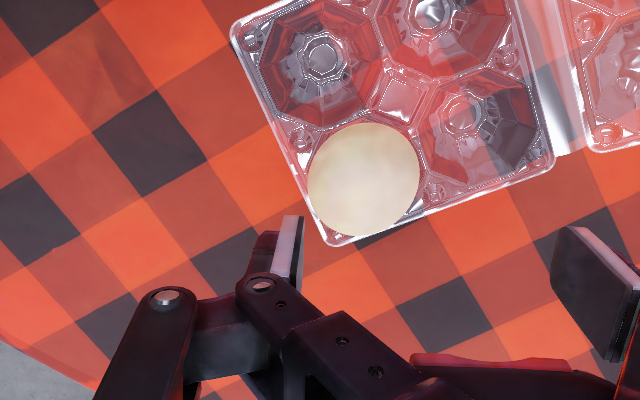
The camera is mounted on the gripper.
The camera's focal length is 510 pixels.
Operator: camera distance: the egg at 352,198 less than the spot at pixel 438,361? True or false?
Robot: false
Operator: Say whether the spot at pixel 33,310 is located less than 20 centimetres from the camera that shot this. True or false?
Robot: false
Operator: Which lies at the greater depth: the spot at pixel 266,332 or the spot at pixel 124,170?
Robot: the spot at pixel 124,170
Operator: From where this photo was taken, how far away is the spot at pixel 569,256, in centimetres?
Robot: 14.9 centimetres
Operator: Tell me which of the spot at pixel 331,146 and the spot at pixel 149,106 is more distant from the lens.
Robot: the spot at pixel 149,106
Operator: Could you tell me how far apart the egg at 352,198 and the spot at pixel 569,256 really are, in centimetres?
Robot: 7.2 centimetres
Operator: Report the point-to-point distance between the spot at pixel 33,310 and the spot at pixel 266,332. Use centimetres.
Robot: 24.1 centimetres
